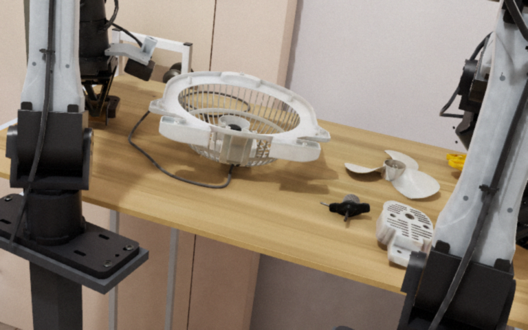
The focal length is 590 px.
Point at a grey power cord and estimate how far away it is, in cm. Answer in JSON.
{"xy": [177, 177], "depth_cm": 86.6}
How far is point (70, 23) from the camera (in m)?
0.63
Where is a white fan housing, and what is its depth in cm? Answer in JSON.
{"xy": [295, 148], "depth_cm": 82.4}
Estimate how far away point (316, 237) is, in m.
0.78
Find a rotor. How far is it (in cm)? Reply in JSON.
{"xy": [347, 208], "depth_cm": 82.0}
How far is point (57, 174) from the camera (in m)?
0.66
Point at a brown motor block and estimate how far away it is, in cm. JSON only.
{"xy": [112, 106], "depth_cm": 99.1}
